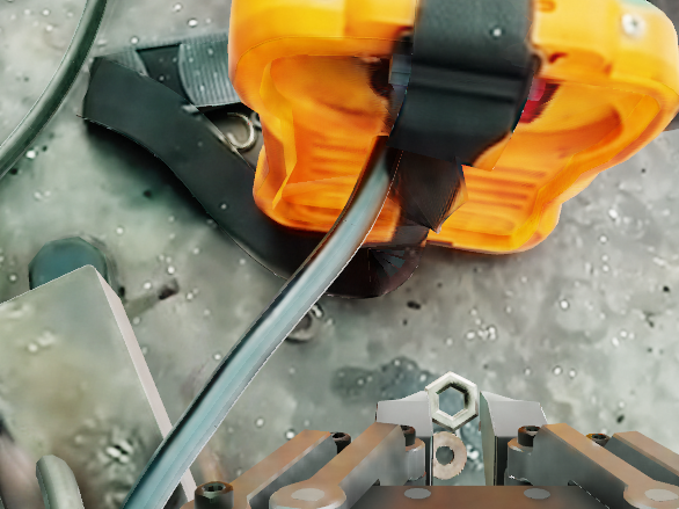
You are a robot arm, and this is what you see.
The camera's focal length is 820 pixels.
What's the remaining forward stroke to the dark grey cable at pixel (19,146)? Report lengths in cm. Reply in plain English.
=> 16.3cm in the pointing direction.
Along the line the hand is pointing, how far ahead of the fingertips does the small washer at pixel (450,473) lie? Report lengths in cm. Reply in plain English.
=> That'd be 17.6cm.
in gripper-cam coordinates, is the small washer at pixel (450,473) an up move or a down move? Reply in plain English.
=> Move down in the image.
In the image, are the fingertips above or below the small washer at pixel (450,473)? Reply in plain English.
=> In the image, the fingertips are above the small washer at pixel (450,473).
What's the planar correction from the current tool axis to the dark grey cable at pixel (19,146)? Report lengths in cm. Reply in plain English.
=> 19.3cm left and 7.5cm up, then it's aligned.
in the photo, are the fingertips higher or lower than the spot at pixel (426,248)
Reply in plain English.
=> In the photo, the fingertips appear lower than the spot at pixel (426,248).
